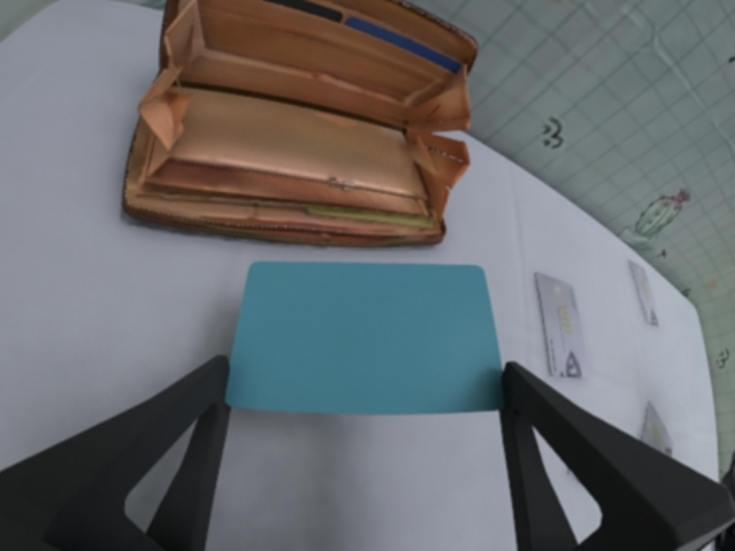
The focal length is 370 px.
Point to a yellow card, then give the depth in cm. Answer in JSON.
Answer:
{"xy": [347, 213], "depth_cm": 21.5}

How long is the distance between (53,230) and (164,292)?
7.2cm

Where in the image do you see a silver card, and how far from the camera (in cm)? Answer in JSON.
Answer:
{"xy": [550, 290], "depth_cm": 28.2}

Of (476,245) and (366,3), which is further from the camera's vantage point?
(476,245)

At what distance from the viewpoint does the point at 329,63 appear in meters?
0.202

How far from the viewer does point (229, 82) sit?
19.9 cm

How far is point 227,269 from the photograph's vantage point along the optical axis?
17.6cm

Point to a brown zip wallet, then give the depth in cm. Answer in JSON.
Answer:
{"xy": [223, 106], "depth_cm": 19.4}

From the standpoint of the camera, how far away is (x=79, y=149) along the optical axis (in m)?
0.161

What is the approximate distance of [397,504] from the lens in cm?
16.1

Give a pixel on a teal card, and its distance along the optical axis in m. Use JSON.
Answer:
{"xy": [444, 358], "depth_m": 0.113}

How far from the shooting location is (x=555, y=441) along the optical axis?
7.2 cm

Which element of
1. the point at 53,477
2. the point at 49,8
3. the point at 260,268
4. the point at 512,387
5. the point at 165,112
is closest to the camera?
the point at 53,477

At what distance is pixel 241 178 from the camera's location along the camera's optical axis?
17.9cm

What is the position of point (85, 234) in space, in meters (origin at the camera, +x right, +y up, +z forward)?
(-0.140, 0.021, 0.148)

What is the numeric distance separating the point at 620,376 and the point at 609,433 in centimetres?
30.5

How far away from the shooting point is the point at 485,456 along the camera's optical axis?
195 millimetres

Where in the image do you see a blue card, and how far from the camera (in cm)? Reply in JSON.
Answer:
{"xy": [436, 58], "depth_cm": 21.2}

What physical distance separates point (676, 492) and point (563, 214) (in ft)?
1.204

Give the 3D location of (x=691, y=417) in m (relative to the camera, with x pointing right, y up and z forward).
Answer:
(0.446, -0.192, 0.351)

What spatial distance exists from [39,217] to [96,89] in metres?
0.103

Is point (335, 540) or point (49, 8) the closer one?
point (335, 540)
